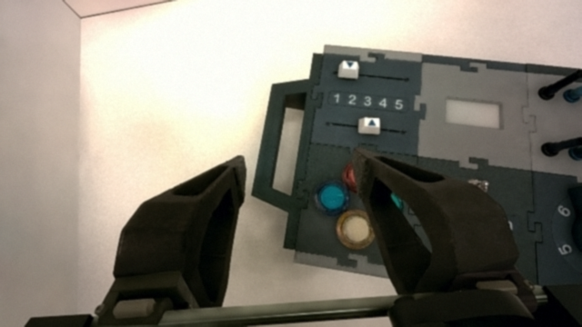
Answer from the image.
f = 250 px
camera-to-point (320, 174) distance:
9.2 inches
gripper nearer point (99, 283) vs point (476, 165):
point (476, 165)
point (320, 174) lateral side relative to the gripper:
right
